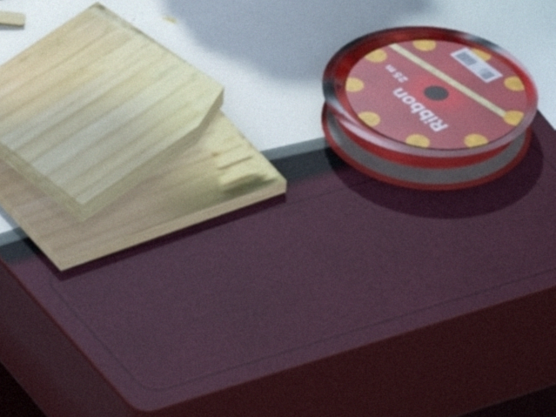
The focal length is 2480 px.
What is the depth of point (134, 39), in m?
1.296
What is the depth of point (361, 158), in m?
1.244
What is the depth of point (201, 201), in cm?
121.1
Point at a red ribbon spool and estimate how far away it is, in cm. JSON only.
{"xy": [373, 103], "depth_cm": 124.3}
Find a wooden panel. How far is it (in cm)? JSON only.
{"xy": [97, 66], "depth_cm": 127.8}
